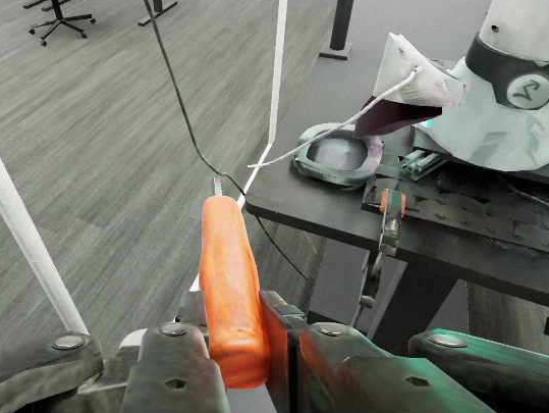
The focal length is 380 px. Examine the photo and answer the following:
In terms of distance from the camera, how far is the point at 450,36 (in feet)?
3.02

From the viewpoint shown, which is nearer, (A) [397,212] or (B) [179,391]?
(B) [179,391]

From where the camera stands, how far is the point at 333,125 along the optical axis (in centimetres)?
61.6

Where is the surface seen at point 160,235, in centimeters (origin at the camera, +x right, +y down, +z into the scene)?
(-53.5, 11.9, 166.3)

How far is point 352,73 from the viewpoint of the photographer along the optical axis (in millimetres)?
789

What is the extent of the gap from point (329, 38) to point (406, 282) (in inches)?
22.12

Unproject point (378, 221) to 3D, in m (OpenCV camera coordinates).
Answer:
(0.119, 0.011, 0.530)

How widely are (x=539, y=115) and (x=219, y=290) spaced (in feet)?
1.69

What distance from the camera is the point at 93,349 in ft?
0.21

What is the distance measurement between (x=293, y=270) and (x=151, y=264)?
1.919ft

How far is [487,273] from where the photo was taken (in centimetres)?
49.5

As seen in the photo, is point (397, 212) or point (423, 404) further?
point (397, 212)

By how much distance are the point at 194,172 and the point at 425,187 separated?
5.018 feet

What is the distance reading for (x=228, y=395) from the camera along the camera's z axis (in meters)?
0.38

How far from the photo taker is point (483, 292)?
1674mm

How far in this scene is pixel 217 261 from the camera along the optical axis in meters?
0.12

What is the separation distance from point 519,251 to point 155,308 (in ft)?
4.04

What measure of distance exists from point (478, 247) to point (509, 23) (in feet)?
0.82

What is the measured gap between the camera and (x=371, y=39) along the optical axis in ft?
2.96

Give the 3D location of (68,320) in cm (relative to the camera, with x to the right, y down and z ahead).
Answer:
(-41.0, 22.0, 70.6)
